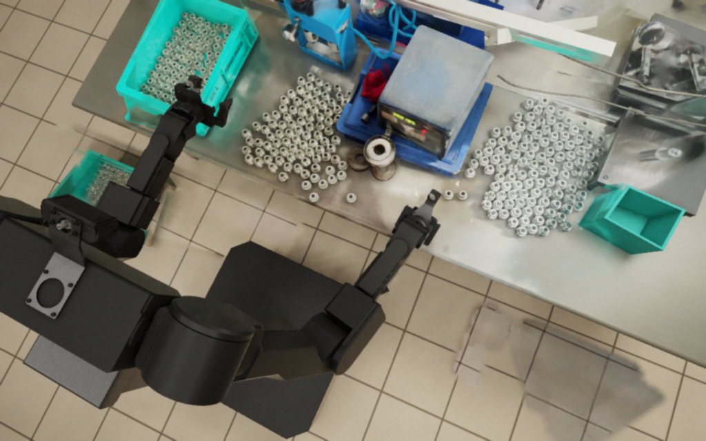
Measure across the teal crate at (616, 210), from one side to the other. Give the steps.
Real size ≈ 15.9 cm
Opposite edges: (616, 245), (645, 193)
Size in pixels = √((645 − 616)² + (245 − 193)²) = 60 px
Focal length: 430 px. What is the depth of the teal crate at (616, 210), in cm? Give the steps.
Depth = focal length × real size ÷ size in pixels = 430 × 15.9 ÷ 60 = 114.0 cm
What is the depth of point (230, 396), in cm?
163.9
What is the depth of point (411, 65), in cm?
108.3
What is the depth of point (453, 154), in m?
1.189
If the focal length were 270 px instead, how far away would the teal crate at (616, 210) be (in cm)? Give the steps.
Depth = focal length × real size ÷ size in pixels = 270 × 15.9 ÷ 60 = 71.5 cm
